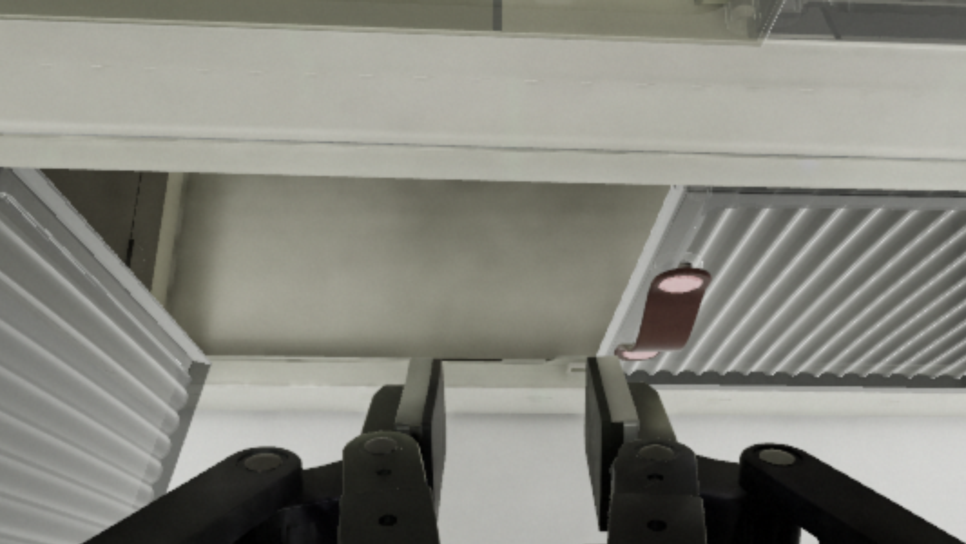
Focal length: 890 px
Along the gripper's pointing direction, the surface at x=69, y=120 lies ahead of the fingertips by 4.5cm.
In the photo, the surface at x=486, y=214 is found to the left of the gripper.
To land the fingertips on the surface at x=794, y=109, translate the gripper 6.5cm to the right, 5.5cm up and 4.2cm forward.
You point straight at the surface at x=69, y=120 after moving 10.8cm to the left and 5.2cm up.
The range from the camera to the surface at x=486, y=214 is 50.9cm.
